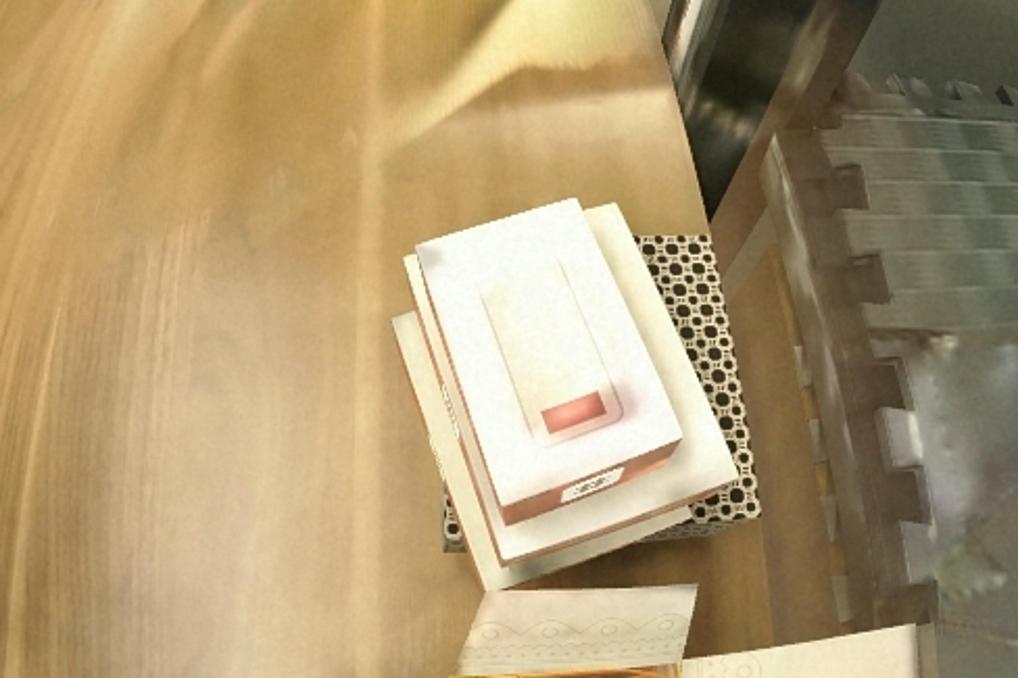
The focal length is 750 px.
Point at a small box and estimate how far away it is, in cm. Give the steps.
Position in the image: (537, 380)
Endpoints: (505, 219), (597, 492)
Apparent size = sqrt((597 - 505)**2 + (492 - 219)**2) = 288 px
True size ~ 7.4 cm
Depth = focal length * true size / apparent size = 750 * 7.4 / 288 = 19.3 cm
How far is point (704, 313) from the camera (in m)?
0.267
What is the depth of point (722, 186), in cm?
49.5
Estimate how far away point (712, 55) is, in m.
0.380
